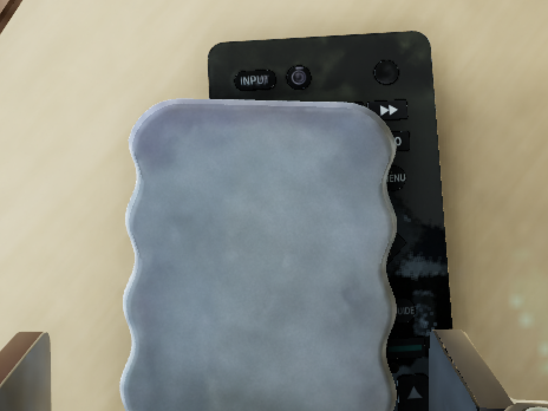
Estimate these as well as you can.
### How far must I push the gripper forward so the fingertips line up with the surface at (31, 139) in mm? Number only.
52

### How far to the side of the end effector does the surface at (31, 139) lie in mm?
left by 59

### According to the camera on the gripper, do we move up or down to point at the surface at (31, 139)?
up

